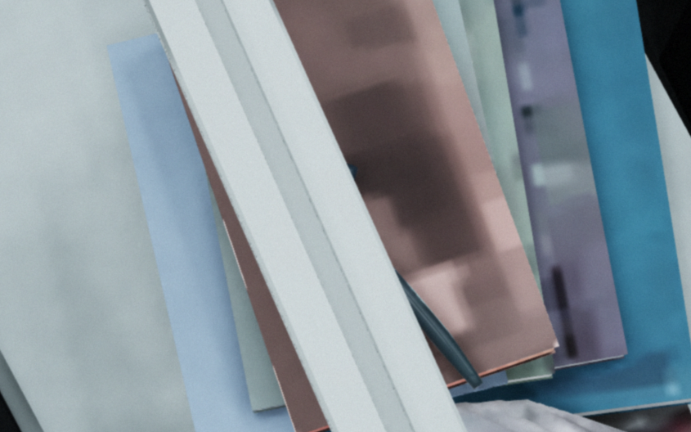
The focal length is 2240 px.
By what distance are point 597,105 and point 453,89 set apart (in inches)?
4.88

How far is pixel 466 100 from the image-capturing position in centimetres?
115.1

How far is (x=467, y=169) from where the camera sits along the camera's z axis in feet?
3.755

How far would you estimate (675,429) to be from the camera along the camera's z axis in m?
1.244

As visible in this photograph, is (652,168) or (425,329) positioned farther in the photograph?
(652,168)

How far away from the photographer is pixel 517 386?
121.5cm

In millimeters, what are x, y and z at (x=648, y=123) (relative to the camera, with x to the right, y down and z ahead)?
(168, -51, 1241)

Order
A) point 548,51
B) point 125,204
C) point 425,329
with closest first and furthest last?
point 425,329 → point 548,51 → point 125,204

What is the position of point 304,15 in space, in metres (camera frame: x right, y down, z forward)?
(-0.021, -0.104, 1.161)

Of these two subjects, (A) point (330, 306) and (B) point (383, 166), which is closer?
(A) point (330, 306)

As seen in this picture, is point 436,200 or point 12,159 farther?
point 12,159

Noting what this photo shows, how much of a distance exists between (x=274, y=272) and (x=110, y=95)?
0.637 metres

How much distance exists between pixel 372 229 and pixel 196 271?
1.582 feet

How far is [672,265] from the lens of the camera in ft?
4.022

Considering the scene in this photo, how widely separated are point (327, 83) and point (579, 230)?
0.544 ft

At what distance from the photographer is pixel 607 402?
3.979 feet

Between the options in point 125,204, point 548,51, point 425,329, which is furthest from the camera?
point 125,204

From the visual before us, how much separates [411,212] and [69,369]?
264 millimetres

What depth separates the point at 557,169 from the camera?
1218 mm

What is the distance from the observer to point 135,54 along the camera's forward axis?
1.203 meters

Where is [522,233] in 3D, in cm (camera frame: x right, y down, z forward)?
(9.4, 0.9, 118.8)

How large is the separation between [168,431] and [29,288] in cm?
11.8

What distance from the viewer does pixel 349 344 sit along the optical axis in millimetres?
711
